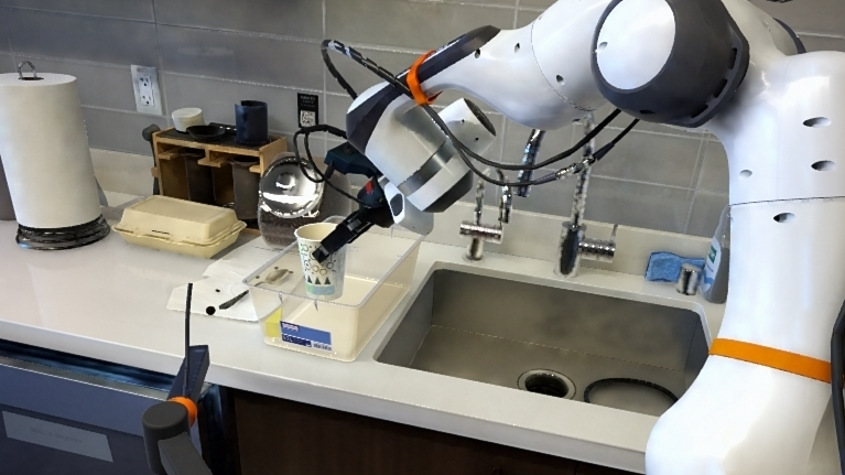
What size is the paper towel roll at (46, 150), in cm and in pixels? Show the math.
Physical size ~ 29.9 cm
Edges: (27, 72), (66, 226)
Size in the image = sqrt((66 - 27)**2 + (226 - 72)**2) = 159 px
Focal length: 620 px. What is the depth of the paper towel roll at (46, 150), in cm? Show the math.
Distance from the camera = focal length * physical size / size in the image = 620 * 29.9 / 159 = 116.6 cm
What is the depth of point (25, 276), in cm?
114.9
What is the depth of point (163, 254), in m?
1.28
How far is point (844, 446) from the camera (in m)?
0.39
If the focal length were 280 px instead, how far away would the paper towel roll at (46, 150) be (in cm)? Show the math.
Distance from the camera = focal length * physical size / size in the image = 280 * 29.9 / 159 = 52.7 cm
